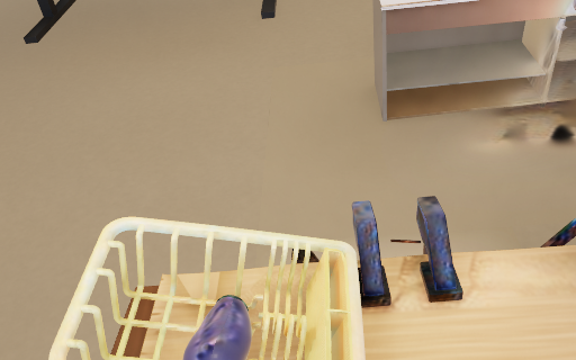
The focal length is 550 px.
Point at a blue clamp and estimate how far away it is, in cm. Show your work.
Location: (369, 242)
Edge pixels: (366, 200), (376, 307)
Size in pixels = sqrt((376 - 366)**2 + (307 - 200)**2) = 107 px
Physical size ~ 8.3 cm
Depth = focal length * physical size / size in pixels = 550 * 8.3 / 107 = 42.7 cm
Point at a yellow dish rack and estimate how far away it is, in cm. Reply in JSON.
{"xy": [335, 341], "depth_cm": 36.1}
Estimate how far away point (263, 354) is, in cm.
36.5
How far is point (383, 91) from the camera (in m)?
1.900
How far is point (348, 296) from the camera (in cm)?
36.4
